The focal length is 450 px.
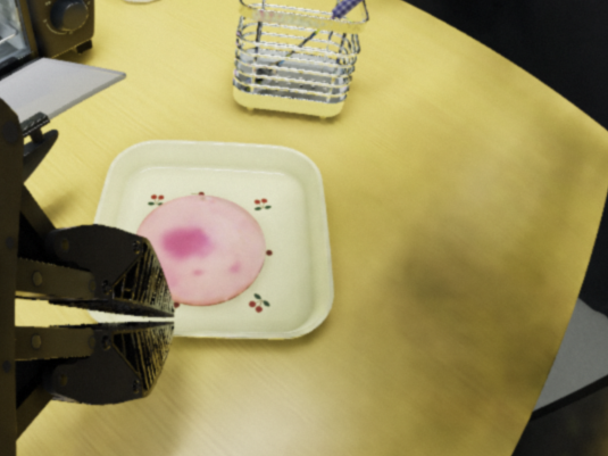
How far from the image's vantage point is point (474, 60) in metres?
0.528

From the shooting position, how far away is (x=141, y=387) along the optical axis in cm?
14.4

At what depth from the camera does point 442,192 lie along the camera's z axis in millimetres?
367

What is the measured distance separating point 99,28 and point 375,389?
469mm

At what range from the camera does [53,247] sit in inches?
4.14

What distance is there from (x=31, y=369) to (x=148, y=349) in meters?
0.056

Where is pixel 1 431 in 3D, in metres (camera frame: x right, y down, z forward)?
(-0.056, 0.036, 0.063)

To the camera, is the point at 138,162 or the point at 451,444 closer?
the point at 451,444

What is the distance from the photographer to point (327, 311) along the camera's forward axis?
0.259m

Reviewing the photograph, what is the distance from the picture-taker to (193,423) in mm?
227

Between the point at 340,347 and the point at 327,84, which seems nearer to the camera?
the point at 340,347

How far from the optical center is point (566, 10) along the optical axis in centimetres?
80.6

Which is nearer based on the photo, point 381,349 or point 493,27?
point 381,349

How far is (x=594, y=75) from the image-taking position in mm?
847

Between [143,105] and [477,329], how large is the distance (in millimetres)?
330

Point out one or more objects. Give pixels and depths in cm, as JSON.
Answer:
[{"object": "white square food dish", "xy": [291, 223], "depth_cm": 31.6}, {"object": "silver wire utensil basket", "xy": [317, 77], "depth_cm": 41.5}, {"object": "pink round ham slice", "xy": [199, 254], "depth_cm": 28.5}]

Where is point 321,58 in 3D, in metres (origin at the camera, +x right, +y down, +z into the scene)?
(0.017, -0.166, 0.418)

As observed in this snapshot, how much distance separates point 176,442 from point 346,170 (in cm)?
24.2
